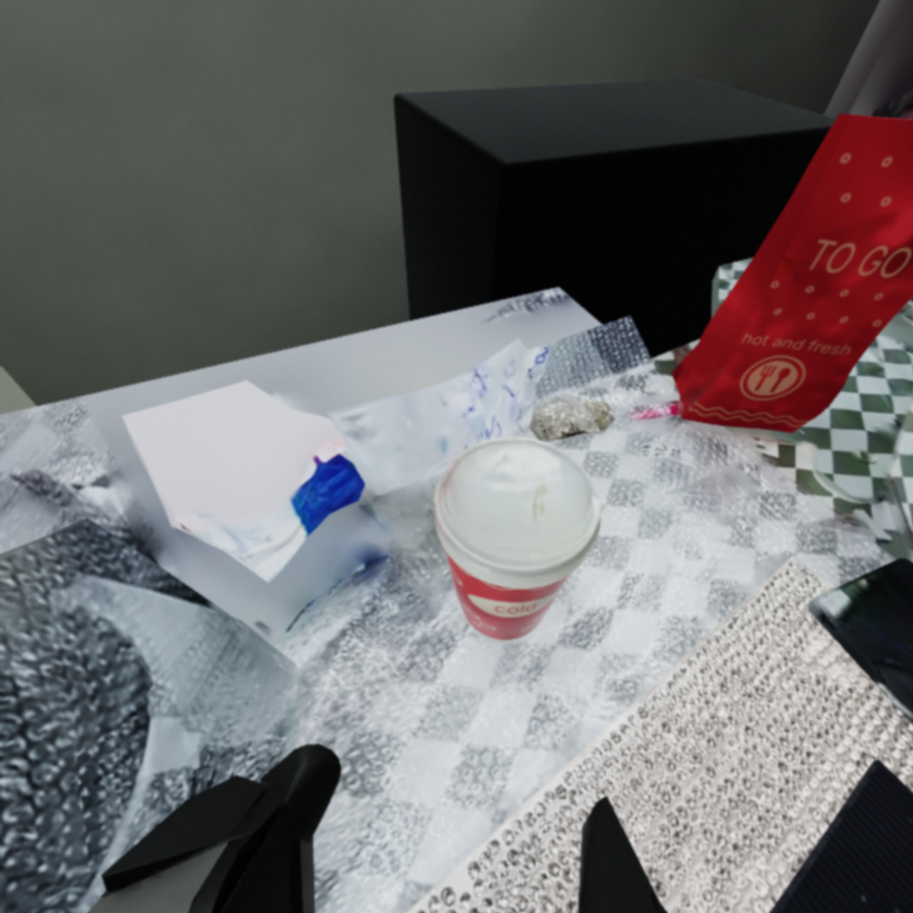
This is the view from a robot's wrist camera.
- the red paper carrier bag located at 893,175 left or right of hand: right
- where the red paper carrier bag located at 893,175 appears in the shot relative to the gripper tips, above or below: above
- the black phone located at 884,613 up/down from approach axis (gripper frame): down 6.0 centimeters
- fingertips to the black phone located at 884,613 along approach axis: 21.4 centimeters
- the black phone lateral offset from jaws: right 27.8 centimeters
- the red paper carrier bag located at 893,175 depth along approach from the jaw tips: 23.6 centimeters
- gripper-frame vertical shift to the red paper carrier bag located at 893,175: up 22.8 centimeters
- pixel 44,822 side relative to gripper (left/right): left
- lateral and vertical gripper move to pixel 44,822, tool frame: left 17.5 centimeters, down 8.7 centimeters
